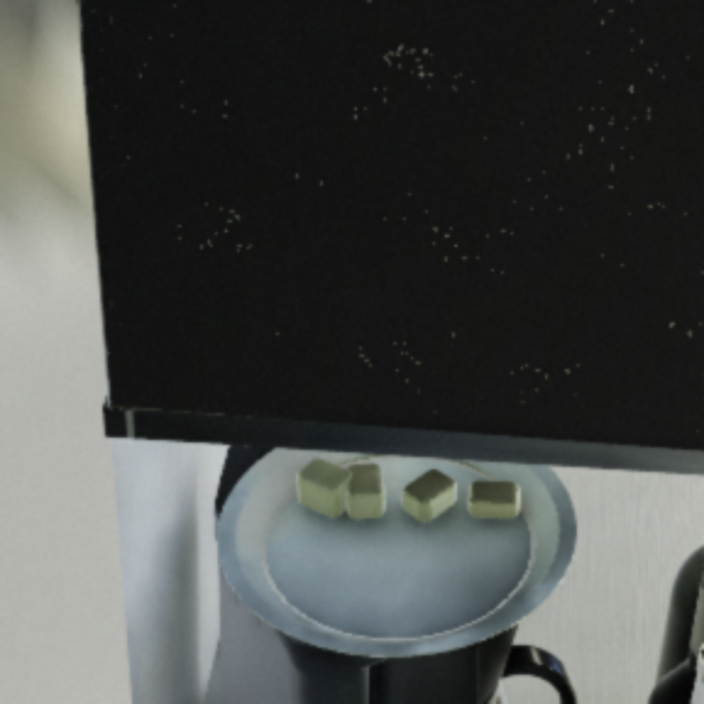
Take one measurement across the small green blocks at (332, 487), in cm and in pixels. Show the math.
Actual size ~ 5.3 cm
Endpoints: (298, 487), (383, 487)
Size in pixels = 383 - 298 = 85 px
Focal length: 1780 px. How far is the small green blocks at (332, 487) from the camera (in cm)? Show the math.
Distance = focal length * actual size / size in pixels = 1780 * 5.3 / 85 = 111.0 cm
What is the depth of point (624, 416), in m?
0.876
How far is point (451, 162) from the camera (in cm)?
79.1
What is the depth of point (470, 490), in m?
1.095
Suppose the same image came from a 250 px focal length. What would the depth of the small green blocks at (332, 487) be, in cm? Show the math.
Distance = focal length * actual size / size in pixels = 250 * 5.3 / 85 = 15.6 cm
